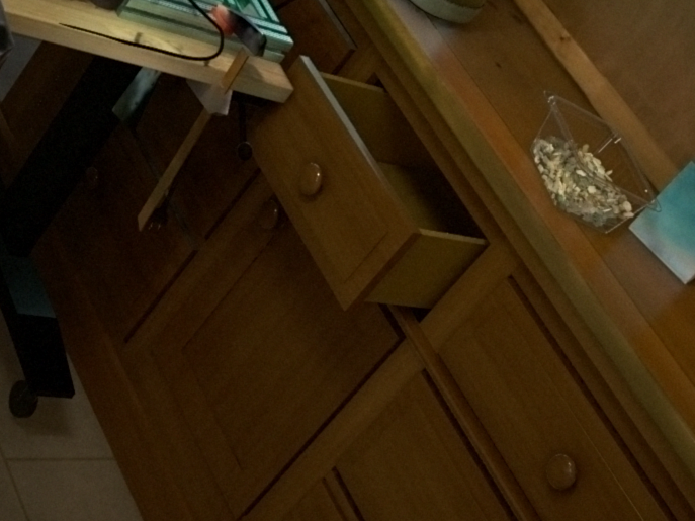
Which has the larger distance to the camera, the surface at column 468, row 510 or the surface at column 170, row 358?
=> the surface at column 170, row 358
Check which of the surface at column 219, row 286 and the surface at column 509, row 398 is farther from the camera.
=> the surface at column 219, row 286
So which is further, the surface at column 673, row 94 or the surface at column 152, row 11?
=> the surface at column 673, row 94
